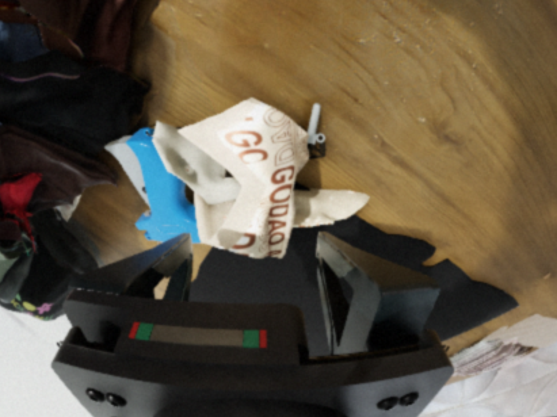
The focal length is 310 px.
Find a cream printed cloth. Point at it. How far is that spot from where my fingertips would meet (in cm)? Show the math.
Where the fingertips would meet: pixel (255, 246), depth ~ 15.7 cm
Cream printed cloth: pixel (241, 202), depth ~ 18.3 cm
Forward = object depth - fingertip depth = 18.3 - 15.7 = 2.6 cm
Right of the fingertips ~ -0.9 cm
Down from the fingertips ~ -2.1 cm
Straight-line distance = sqrt(forward**2 + right**2 + down**2) = sqrt(2.6**2 + (-0.9)**2 + (-2.1)**2) = 3.5 cm
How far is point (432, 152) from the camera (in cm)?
19.6
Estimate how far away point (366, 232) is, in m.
0.251
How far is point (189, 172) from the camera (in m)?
0.226
